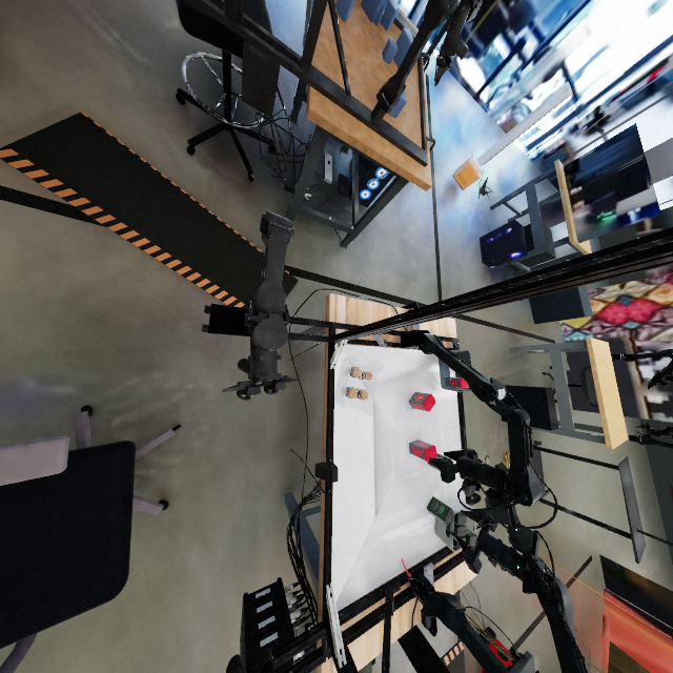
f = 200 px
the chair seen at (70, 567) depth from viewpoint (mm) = 596
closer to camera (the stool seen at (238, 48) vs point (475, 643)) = point (475, 643)
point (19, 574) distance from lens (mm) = 554
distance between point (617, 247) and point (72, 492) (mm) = 1294
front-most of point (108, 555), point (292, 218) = point (108, 555)
